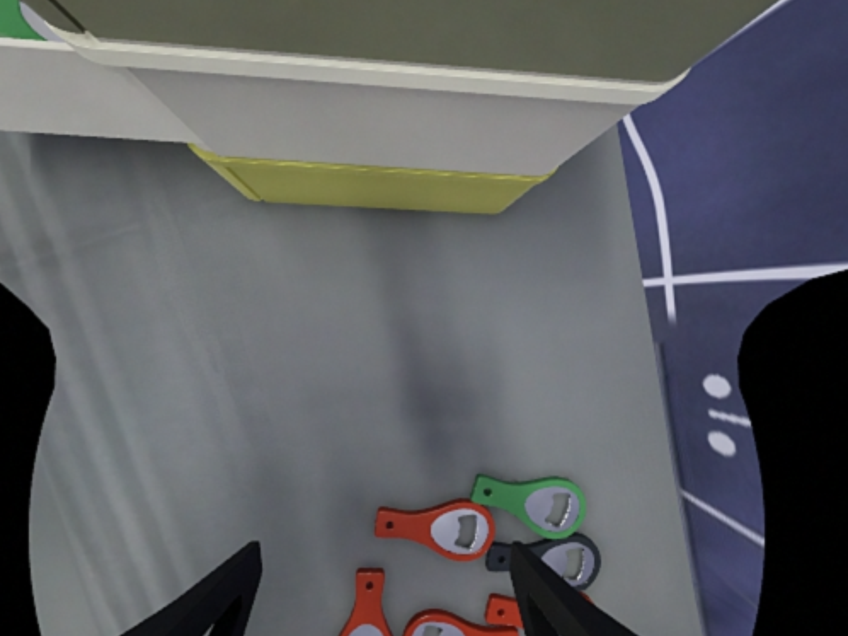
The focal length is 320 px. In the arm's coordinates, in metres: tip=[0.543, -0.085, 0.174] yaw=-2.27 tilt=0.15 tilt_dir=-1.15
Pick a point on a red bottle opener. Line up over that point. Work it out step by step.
Red bottle opener: pixel (365, 621)
Going straight down, the gripper lands at: (380, 425)
Error right in the picture ≈ -0.011 m
Error up in the picture ≈ -0.153 m
Picture right, in the arm's axes = (cos(yaw), sin(yaw)) = (cos(-2.27), sin(-2.27)) = (-0.644, -0.765)
Picture up, in the arm's axes = (-sin(yaw), cos(yaw)) = (0.765, -0.644)
Move = error right · picture right + error up · picture up = -0.011 · (-0.644, -0.765) + (-0.153) · (0.765, -0.644) = (-0.110, 0.107) m
New position = tip + move = (0.543, -0.085) + (-0.110, 0.107) = (0.433, 0.022) m
Length of the move = √((-0.110)² + 0.107²) = 0.153 m
Lined up already (within 0.02 m)? 0.153 ≥ 0.02, so no
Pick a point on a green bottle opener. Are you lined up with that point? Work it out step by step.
Green bottle opener: pixel (513, 497)
Going straight down, the gripper lands at: (380, 425)
Error right in the picture ≈ 0.105 m
Error up in the picture ≈ -0.057 m
Picture right, in the arm's axes = (cos(yaw), sin(yaw)) = (cos(-2.27), sin(-2.27)) = (-0.644, -0.765)
Picture up, in the arm's axes = (-sin(yaw), cos(yaw)) = (0.765, -0.644)
Move = error right · picture right + error up · picture up = 0.105 · (-0.644, -0.765) + (-0.057) · (0.765, -0.644) = (-0.111, -0.044) m
New position = tip + move = (0.543, -0.085) + (-0.111, -0.044) = (0.432, -0.129) m
Length of the move = √((-0.111)² + (-0.044)²) = 0.119 m
Lined up (within 0.02 m)? 0.119 ≥ 0.02, so no
